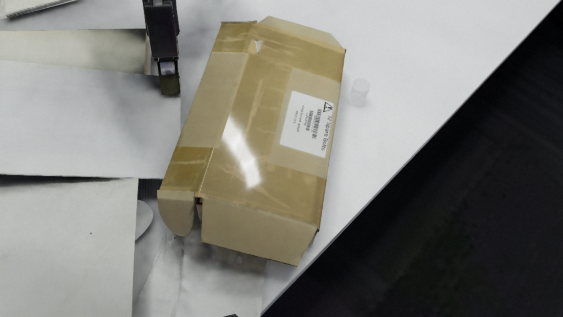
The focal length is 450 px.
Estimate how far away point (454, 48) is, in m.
0.652
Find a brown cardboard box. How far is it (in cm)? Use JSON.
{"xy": [286, 126], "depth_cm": 48.5}
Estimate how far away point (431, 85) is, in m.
0.610
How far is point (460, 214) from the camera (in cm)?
132.7
